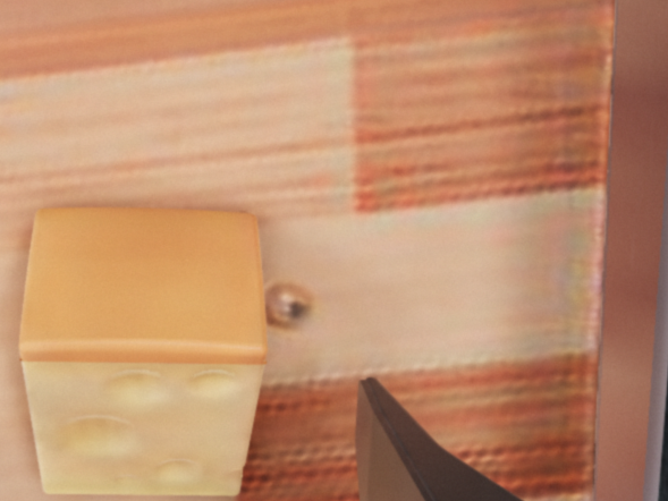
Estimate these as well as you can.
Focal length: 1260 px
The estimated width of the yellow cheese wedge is 38 millimetres.
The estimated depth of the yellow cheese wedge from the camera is 194 millimetres.
